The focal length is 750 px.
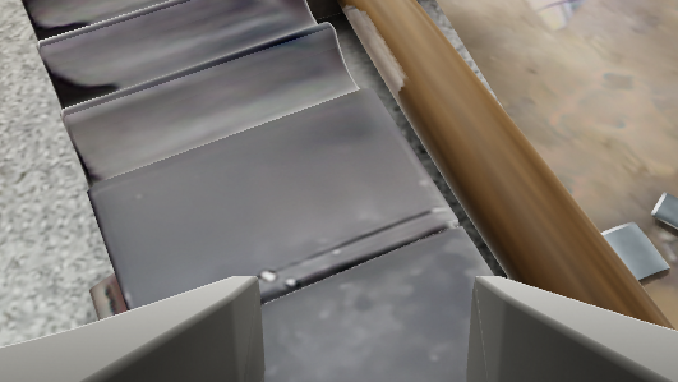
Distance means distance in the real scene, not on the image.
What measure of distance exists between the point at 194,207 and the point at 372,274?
0.03 meters

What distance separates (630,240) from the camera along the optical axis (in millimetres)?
293

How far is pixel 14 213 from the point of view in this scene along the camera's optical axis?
0.27 m

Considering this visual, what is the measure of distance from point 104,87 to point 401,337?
0.279 feet

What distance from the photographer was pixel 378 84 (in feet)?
1.00

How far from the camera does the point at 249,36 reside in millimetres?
167

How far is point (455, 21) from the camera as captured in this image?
1.216 feet

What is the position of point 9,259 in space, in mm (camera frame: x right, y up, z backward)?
(-115, -24, -263)

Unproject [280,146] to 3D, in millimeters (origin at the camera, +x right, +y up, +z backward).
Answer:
(-11, 8, -140)

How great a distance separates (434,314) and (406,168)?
0.03 metres

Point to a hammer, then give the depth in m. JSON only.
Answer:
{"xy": [521, 226], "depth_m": 0.237}

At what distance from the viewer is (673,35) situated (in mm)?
363

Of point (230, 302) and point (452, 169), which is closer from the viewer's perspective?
point (230, 302)

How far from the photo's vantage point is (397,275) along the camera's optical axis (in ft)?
0.41

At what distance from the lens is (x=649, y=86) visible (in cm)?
34.6

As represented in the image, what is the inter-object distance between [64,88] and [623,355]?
14.3 centimetres

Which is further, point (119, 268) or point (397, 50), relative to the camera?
point (397, 50)
